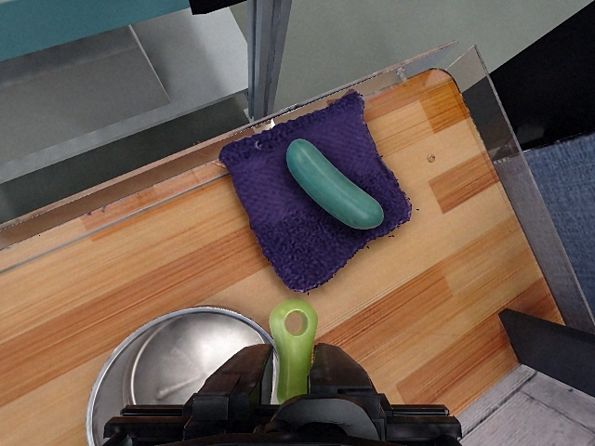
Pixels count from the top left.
* **farther from viewpoint the green cucumber near <306, 172> vs pixel <287, 64>:** Pixel <287, 64>
* **pixel <120, 435> camera distance:** 7 cm
* **depth to pixel <306, 368>:** 11 cm
